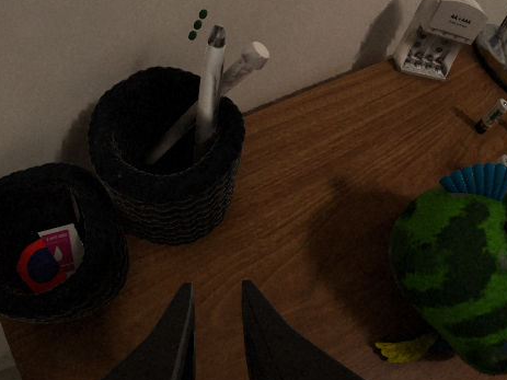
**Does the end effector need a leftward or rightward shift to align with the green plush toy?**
right

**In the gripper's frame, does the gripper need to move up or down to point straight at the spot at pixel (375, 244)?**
down

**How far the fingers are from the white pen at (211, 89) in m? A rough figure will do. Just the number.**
0.09

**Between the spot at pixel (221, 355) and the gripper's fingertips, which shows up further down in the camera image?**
the spot at pixel (221, 355)

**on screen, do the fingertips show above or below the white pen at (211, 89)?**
below

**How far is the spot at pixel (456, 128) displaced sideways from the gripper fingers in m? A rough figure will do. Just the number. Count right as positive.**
0.26

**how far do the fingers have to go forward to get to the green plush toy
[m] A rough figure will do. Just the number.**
0.02

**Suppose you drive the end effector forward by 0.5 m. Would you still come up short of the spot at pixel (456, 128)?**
no

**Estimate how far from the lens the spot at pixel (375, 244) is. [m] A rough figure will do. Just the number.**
0.24

